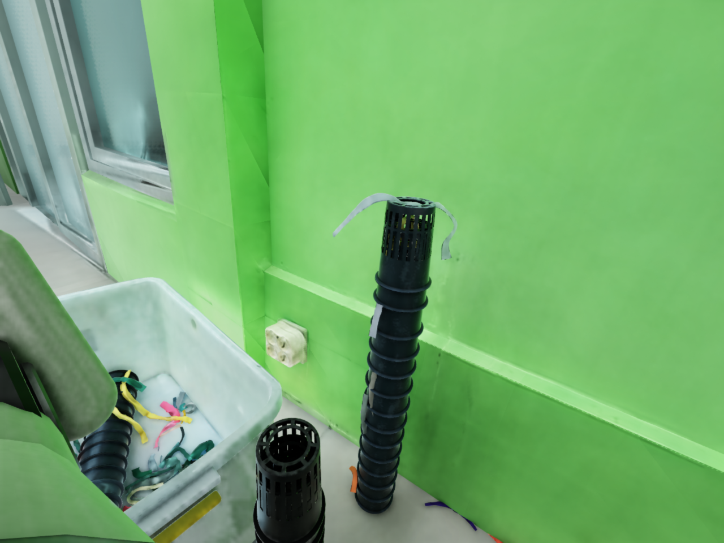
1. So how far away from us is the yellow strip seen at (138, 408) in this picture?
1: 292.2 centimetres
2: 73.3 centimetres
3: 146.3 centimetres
2: 73.3 centimetres
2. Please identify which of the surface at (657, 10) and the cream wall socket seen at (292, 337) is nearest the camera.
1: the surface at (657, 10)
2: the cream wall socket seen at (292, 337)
1: the surface at (657, 10)
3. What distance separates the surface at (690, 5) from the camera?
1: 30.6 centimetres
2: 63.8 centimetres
1: 30.6 centimetres
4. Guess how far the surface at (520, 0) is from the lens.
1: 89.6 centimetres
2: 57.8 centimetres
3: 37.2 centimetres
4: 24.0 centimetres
3: 37.2 centimetres
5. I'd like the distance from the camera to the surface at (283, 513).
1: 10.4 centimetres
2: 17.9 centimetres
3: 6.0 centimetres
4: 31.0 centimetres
4: 31.0 centimetres
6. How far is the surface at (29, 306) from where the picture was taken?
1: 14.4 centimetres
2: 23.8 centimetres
1: 14.4 centimetres
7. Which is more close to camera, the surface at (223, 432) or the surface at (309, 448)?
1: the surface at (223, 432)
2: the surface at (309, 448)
2: the surface at (309, 448)
